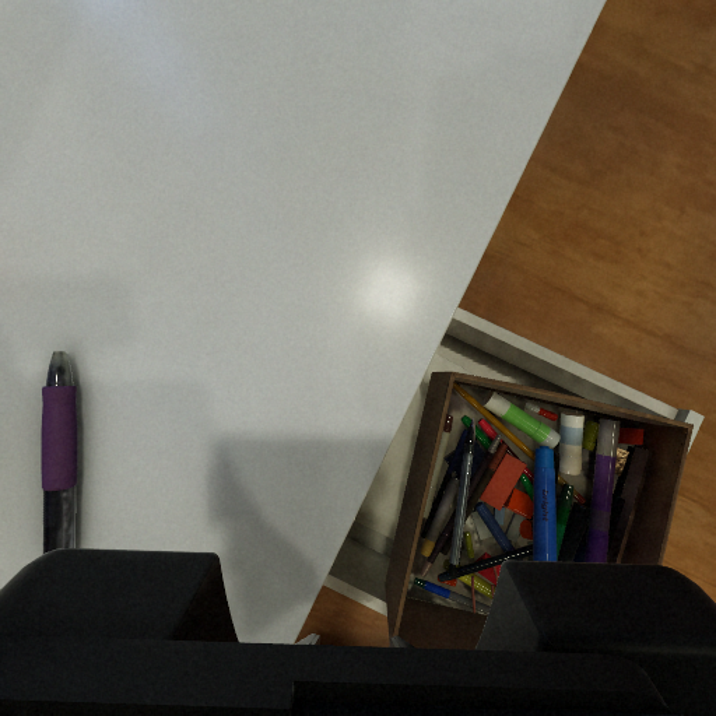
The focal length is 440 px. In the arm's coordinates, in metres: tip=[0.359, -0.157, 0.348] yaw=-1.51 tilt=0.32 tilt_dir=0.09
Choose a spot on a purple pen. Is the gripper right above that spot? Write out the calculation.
Purple pen: at (66, 431)
Going straight down, the gripper lands at: (361, 450)
Error right in the image ≈ -0.115 m
Error up in the image ≈ 0.061 m
Image right, in the arm's axes = (cos(yaw), sin(yaw)) = (cos(-1.51), sin(-1.51)) = (0.061, -0.998)
Image up, in the arm's axes = (-sin(yaw), cos(yaw)) = (0.998, 0.061)
Move = error right * image right + error up * image up = -0.115 * (0.061, -0.998) + 0.061 * (0.998, 0.061) = (0.054, 0.118) m
Goal = tip + move = (0.359, -0.157) + (0.054, 0.118) = (0.413, -0.039) m
Distance to move = sqrt(0.054^2 + 0.118^2) = 0.130 m
Lined up (within 0.02 m)? 0.130 >= 0.02, so no
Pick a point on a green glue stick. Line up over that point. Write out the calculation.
Green glue stick: at (518, 420)
Going straight down, the gripper lands at: (361, 450)
Error right in the image ≈ 0.150 m
Error up in the image ≈ 0.045 m
Image right, in the arm's axes = (cos(yaw), sin(yaw)) = (cos(-1.51), sin(-1.51)) = (0.061, -0.998)
Image up, in the arm's axes = (-sin(yaw), cos(yaw)) = (0.998, 0.061)
Move = error right * image right + error up * image up = 0.150 * (0.061, -0.998) + 0.045 * (0.998, 0.061) = (0.054, -0.147) m
Goal = tip + move = (0.359, -0.157) + (0.054, -0.147) = (0.413, -0.304) m
Distance to move = sqrt(0.054^2 + (-0.147)^2) = 0.157 m
Lined up before moving (within 0.02 m)? 0.157 >= 0.02, so no
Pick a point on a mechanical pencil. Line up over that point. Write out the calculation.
Mechanical pencil: at (455, 569)
Going straight down, the gripper lands at: (361, 450)
Error right in the image ≈ 0.091 m
Error up in the image ≈ -0.096 m
Image right, in the arm's axes = (cos(yaw), sin(yaw)) = (cos(-1.51), sin(-1.51)) = (0.061, -0.998)
Image up, in the arm's axes = (-sin(yaw), cos(yaw)) = (0.998, 0.061)
Move = error right * image right + error up * image up = 0.091 * (0.061, -0.998) + (-0.096) * (0.998, 0.061) = (-0.090, -0.097) m
Goal = tip + move = (0.359, -0.157) + (-0.090, -0.097) = (0.269, -0.254) m
Distance to move = sqrt((-0.090)^2 + (-0.097)^2) = 0.132 m
Lined up before moving (within 0.02 m)? 0.132 >= 0.02, so no
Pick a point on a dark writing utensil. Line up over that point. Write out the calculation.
Dark writing utensil: at (434, 555)
Going straight down, the gripper lands at: (361, 450)
Error right in the image ≈ 0.075 m
Error up in the image ≈ -0.091 m
Image right, in the arm's axes = (cos(yaw), sin(yaw)) = (cos(-1.51), sin(-1.51)) = (0.061, -0.998)
Image up, in the arm's axes = (-sin(yaw), cos(yaw)) = (0.998, 0.061)
Move = error right * image right + error up * image up = 0.075 * (0.061, -0.998) + (-0.091) * (0.998, 0.061) = (-0.086, -0.080) m
Goal = tip + move = (0.359, -0.157) + (-0.086, -0.080) = (0.273, -0.237) m
Distance to move = sqrt((-0.086)^2 + (-0.080)^2) = 0.117 m
Lined up before moving (within 0.02 m)? 0.117 >= 0.02, so no
